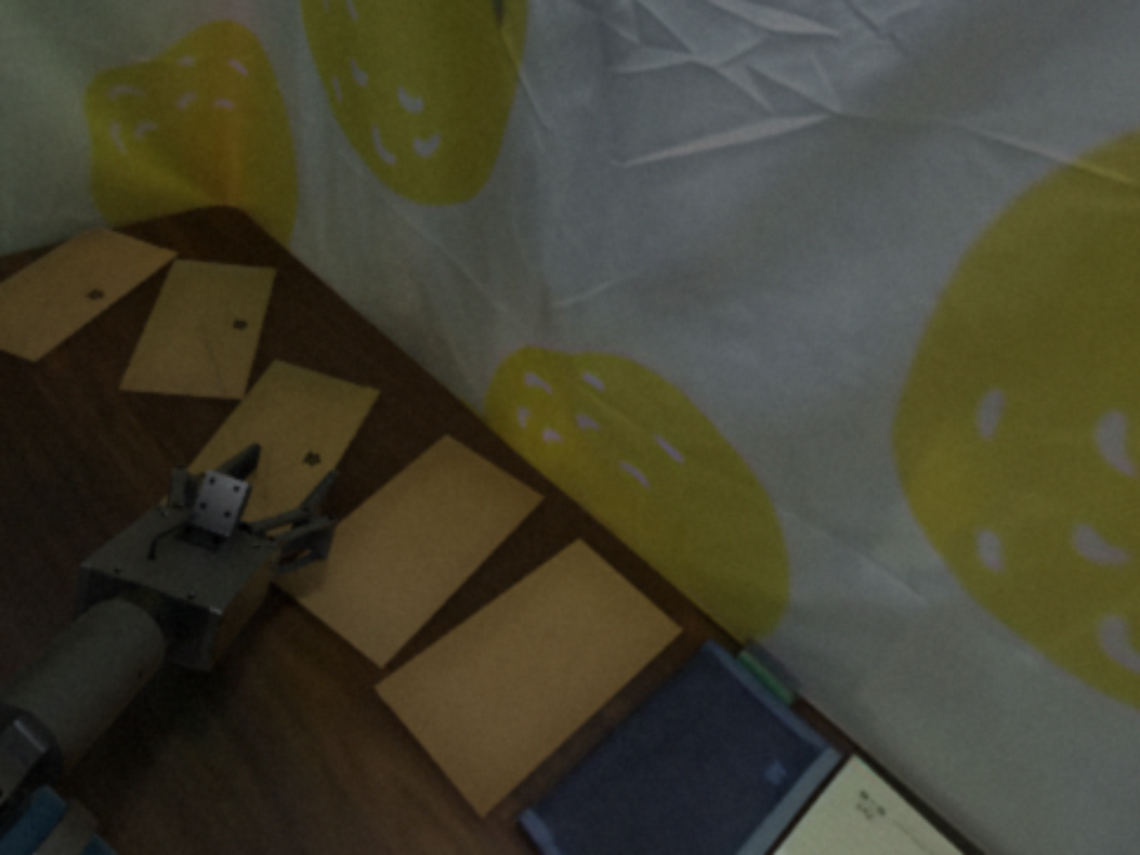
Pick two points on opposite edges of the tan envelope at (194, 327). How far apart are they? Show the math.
True span ≈ 11.1 cm
Edges: (149, 316), (257, 344)
Span in the image = √((257 − 149)² + (344 − 316)²) = 112 px
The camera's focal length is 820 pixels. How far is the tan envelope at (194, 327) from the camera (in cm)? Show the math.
Depth = focal length × true span ÷ span in the image = 820 × 11.1 ÷ 112 = 81.3 cm
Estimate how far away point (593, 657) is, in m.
0.590
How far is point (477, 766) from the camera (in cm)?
51.9
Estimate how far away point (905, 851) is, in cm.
51.5
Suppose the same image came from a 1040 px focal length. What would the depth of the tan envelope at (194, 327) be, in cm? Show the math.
Depth = focal length × true span ÷ span in the image = 1040 × 11.1 ÷ 112 = 103.1 cm
